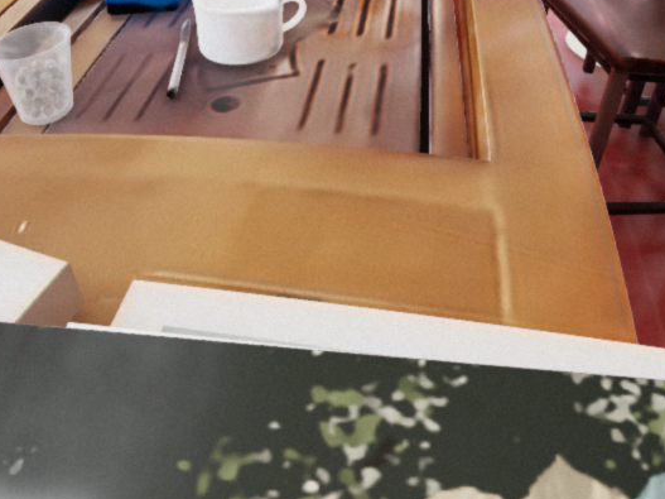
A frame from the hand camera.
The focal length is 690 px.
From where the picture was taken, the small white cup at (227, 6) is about 59.7 cm away.
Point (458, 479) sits 17.3 cm from the camera.
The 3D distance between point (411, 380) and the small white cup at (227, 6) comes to 49.1 cm.
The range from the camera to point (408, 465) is 17.7 cm.
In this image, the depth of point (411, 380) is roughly 19.6 cm.
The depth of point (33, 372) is 19.9 cm.
